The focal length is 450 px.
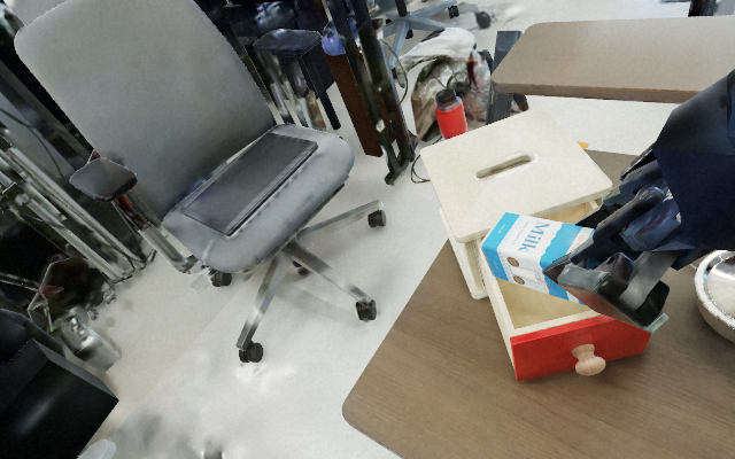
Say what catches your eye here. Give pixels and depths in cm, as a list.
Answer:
- dark grey slab [278,155]: 126.0 cm
- red bottle [445,99]: 157.1 cm
- silver metal pot [725,328]: 38.3 cm
- grey office chair [140,63]: 116.8 cm

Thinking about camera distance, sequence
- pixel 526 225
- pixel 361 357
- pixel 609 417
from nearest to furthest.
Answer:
pixel 526 225
pixel 609 417
pixel 361 357

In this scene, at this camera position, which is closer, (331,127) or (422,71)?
(422,71)

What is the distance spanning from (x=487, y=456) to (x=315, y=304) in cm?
114.3

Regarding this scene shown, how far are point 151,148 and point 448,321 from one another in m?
1.04

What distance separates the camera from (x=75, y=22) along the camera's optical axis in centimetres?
108.5

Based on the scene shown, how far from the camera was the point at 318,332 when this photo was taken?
1418 mm

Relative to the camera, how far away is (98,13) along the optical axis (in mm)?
1111

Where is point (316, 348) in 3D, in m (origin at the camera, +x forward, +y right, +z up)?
(1.380, -0.157, -0.364)

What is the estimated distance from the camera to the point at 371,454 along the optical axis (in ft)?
3.67

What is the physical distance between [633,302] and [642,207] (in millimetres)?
48

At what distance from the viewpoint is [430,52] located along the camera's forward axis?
1708mm

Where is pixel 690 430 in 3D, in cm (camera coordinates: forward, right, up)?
(35.6, 25.6, -15.9)

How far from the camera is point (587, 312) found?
13.93 inches

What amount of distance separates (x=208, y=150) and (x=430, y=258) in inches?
30.16

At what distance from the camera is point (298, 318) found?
1481 mm

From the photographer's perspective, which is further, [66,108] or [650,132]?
[650,132]

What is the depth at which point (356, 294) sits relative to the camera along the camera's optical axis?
53.14 inches
